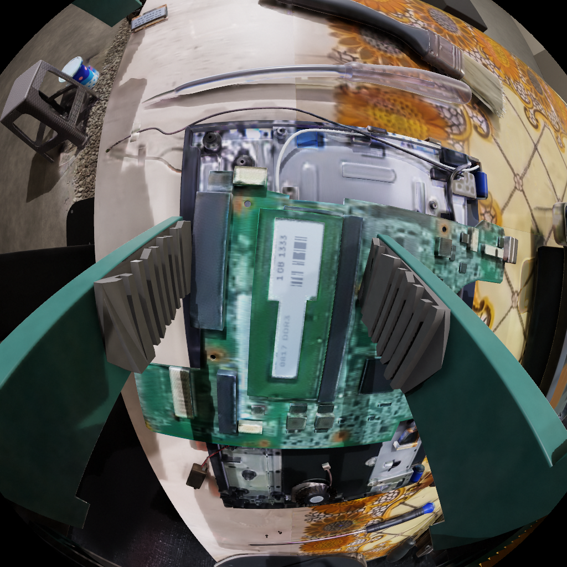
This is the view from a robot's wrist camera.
Which is farther away in this picture, pixel x=307, y=271 or the gray-brown stool at pixel x=78, y=137?
The gray-brown stool at pixel x=78, y=137
How much farther than the flat paintbrush at pixel x=457, y=71 is the black handled screwdriver at pixel x=403, y=517 from the camera?
3.3 in
Which is nearer to the camera, would you say: the black laptop fan at pixel x=305, y=494 or the clear handled screwdriver at pixel x=416, y=83?
The clear handled screwdriver
